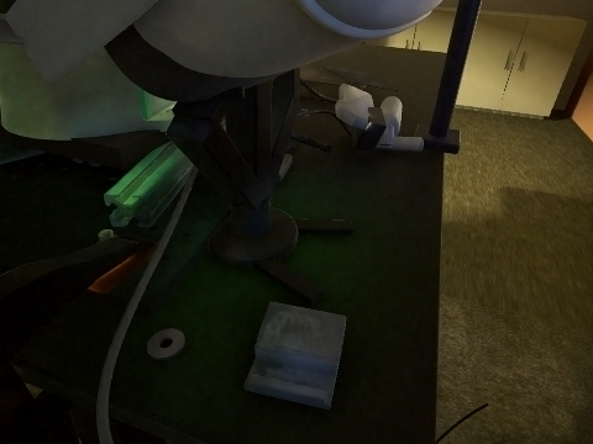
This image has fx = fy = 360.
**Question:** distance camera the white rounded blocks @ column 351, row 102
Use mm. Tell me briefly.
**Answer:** About 395 mm.

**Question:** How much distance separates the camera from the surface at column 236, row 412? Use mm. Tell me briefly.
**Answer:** I'd say 172 mm.

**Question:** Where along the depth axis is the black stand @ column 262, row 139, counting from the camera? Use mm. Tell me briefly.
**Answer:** 232 mm or so.

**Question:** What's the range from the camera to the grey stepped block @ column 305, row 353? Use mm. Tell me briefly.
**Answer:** I'd say 182 mm.

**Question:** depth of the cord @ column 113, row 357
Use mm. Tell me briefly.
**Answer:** Depth: 177 mm.

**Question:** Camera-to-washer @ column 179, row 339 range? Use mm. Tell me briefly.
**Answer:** The depth is 203 mm.

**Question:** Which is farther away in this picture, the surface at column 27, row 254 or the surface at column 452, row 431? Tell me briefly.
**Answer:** The surface at column 452, row 431, it's more distant.

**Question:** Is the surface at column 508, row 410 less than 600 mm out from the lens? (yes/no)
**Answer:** no

